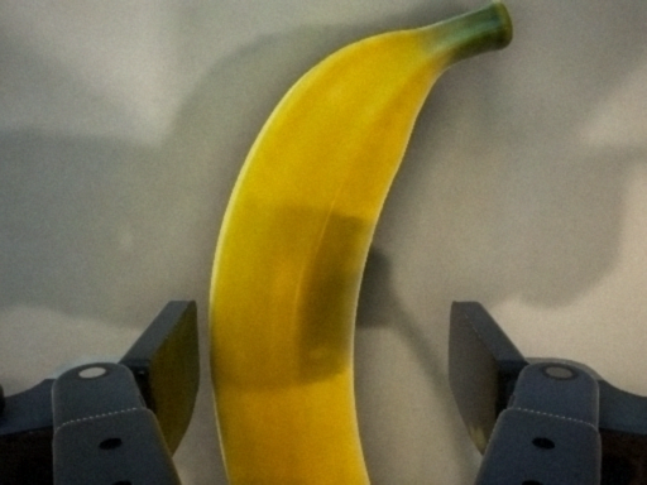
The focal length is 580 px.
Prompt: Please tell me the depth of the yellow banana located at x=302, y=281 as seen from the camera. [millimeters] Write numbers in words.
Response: one hundred twenty-two millimetres

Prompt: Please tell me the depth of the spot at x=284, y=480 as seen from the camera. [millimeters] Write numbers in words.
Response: one hundred thirty-two millimetres

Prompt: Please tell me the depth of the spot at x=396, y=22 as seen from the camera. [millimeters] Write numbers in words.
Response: one hundred forty-five millimetres

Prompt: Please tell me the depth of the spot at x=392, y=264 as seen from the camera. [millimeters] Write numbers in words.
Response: one hundred fifty-nine millimetres

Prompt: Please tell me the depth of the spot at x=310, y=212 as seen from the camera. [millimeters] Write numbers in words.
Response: one hundred twenty millimetres

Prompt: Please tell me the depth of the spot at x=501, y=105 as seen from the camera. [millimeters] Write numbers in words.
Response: one hundred fifty millimetres

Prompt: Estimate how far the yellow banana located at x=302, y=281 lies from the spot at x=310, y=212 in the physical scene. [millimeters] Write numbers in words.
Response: fourteen millimetres

